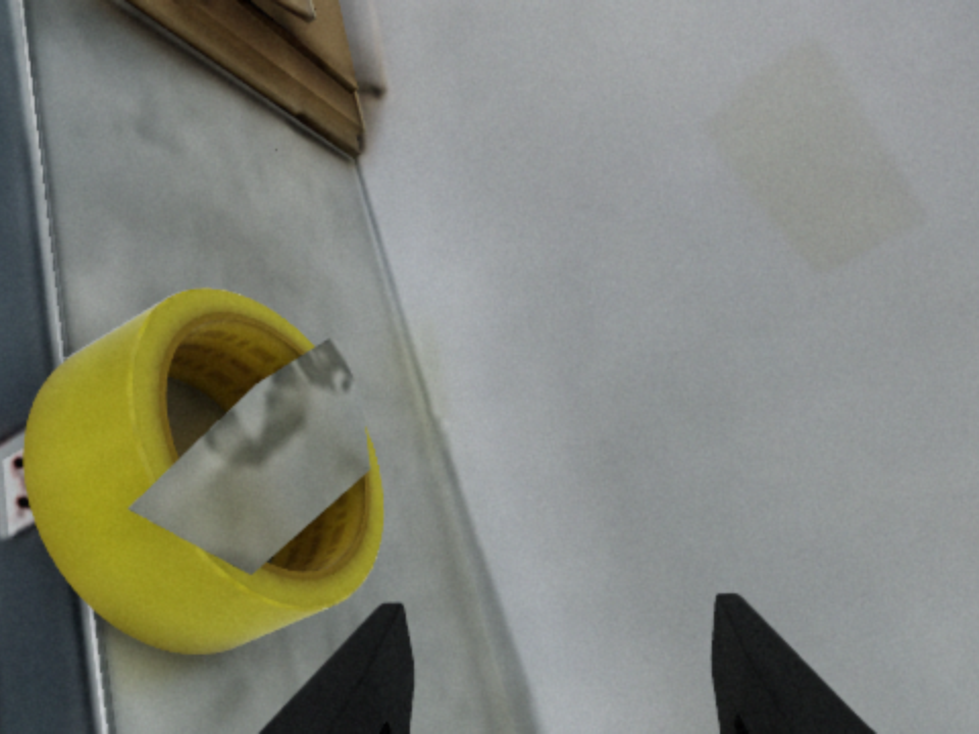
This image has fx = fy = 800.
Prompt: Should you shift left or right to be lined up with the spot at pixel [606, 673]?
Response: right

Prompt: How far is the spot at pixel [335, 288] from the end of the gripper fingers (inches)?
Response: 11.4 inches

Prompt: From the end effector's own viewpoint, up or down to point at the flat carton at [286, 60]?
Response: up

Prompt: How far forward, along the gripper's axis, is the flat carton at [286, 60] from the tips of the jaws (inches)?
Response: 13.5 inches

Prompt: What left-right and up-down translation of the end effector aligns it with the spot at pixel [553, 60], leaving depth alone (inches)?
Response: left by 0.0 inches, then up by 1.3 inches

